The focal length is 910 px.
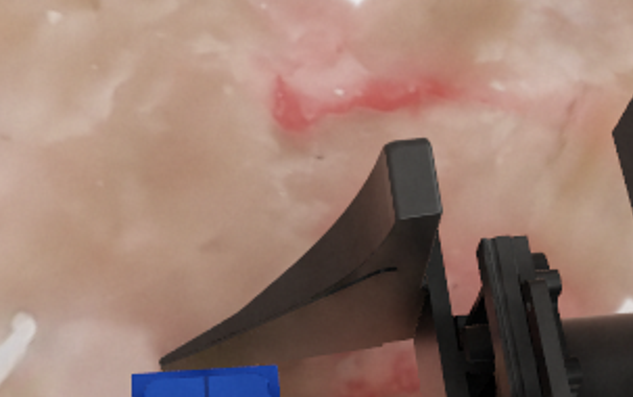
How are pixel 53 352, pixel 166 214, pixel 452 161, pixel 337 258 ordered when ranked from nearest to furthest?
pixel 337 258 → pixel 53 352 → pixel 166 214 → pixel 452 161

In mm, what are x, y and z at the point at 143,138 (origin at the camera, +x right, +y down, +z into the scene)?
(-66, -23, 347)

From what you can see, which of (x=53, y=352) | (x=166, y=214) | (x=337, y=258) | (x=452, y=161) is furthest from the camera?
(x=452, y=161)

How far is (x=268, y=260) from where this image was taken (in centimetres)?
33.2

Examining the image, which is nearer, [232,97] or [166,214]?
[166,214]

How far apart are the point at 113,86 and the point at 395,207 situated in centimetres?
18.6

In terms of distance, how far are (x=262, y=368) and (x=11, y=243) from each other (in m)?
0.16

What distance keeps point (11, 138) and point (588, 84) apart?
0.23 meters

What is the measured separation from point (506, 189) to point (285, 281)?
0.14m

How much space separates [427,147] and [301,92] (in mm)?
161

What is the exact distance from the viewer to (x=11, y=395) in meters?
0.30

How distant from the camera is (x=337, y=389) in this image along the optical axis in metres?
0.32

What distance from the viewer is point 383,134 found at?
36.0 centimetres

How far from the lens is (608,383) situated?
208 millimetres

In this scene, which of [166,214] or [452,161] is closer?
[166,214]

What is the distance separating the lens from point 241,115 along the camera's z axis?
35.6cm

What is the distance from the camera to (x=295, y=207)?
34.2cm

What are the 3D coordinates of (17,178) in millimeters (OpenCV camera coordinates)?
(-112, -8, 334)

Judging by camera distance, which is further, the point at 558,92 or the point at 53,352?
the point at 558,92

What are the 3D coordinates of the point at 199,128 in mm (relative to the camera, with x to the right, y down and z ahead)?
(-45, -27, 352)

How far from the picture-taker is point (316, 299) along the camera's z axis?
24.0 cm

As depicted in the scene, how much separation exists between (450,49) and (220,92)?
3.79 inches

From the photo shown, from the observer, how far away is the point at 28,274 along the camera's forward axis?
0.32 metres
